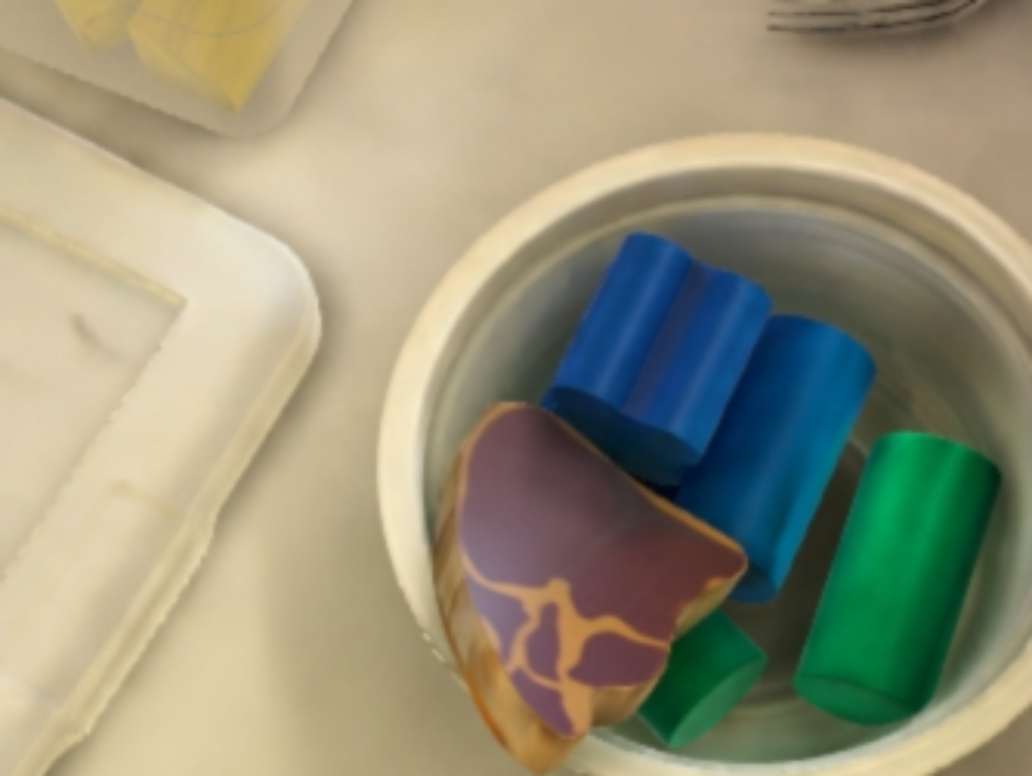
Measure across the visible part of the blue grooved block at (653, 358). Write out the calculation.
Actual span ≈ 3.6 cm
Edge pixels: (579, 321), (729, 396)
Span in pixels = √((729 − 579)² + (396 − 321)²) = 168 px
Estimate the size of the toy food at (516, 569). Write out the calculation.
Actual span ≈ 5.9 cm
Edge pixels: (437, 510), (659, 676)
Span in pixels = √((659 − 437)² + (676 − 510)²) = 277 px
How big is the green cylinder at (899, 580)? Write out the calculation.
Actual span ≈ 6.5 cm
Edge pixels: (852, 723), (946, 439)
Span in pixels = √((946 − 852)² + (723 − 439)²) = 299 px
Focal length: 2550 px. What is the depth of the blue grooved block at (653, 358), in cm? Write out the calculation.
Distance = focal length × actual span / span in pixels = 2550 × 3.6 / 168 = 54.6 cm
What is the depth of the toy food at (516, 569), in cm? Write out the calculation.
Distance = focal length × actual span / span in pixels = 2550 × 5.9 / 277 = 54.3 cm
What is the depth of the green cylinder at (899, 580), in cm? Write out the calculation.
Distance = focal length × actual span / span in pixels = 2550 × 6.5 / 299 = 55.4 cm
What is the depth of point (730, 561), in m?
0.549
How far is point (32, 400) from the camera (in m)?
0.625
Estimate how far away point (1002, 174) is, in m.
0.620
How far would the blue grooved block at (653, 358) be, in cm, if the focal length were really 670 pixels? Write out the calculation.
Distance = focal length × actual span / span in pixels = 670 × 3.6 / 168 = 14.4 cm
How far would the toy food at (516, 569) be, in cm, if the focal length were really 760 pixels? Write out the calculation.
Distance = focal length × actual span / span in pixels = 760 × 5.9 / 277 = 16.2 cm
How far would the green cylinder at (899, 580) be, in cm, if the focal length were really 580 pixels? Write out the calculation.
Distance = focal length × actual span / span in pixels = 580 × 6.5 / 299 = 12.6 cm
